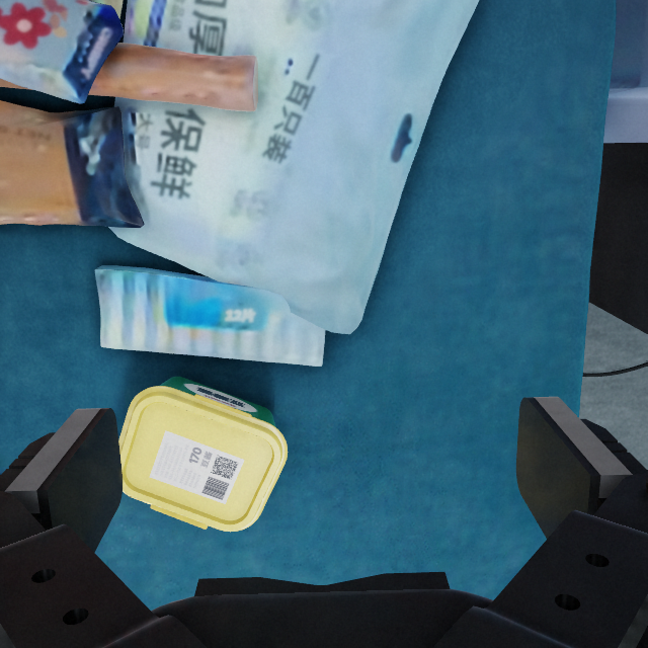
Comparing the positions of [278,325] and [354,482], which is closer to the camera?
[278,325]

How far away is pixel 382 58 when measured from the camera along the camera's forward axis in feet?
1.26

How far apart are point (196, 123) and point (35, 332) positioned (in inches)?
6.78

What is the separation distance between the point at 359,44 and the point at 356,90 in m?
0.03

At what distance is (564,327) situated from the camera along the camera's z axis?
447mm

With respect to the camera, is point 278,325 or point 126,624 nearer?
point 126,624

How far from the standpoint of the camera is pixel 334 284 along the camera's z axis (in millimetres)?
416

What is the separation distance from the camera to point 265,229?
409 millimetres

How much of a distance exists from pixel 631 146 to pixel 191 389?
403mm

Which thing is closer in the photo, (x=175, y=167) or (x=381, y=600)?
(x=381, y=600)

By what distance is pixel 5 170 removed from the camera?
15.50 inches

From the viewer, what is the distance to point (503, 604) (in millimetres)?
69

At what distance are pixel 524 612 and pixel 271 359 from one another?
0.37 m

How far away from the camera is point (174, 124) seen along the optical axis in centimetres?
39.7

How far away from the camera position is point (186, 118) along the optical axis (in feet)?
1.30

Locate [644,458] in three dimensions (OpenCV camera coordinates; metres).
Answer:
(0.614, 0.257, 1.303)

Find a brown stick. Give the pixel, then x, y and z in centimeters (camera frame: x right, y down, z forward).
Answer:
(148, 63), at (-9.4, -14.0, 36.6)

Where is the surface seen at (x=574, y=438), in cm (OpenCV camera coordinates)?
(4.4, 2.0, 12.0)
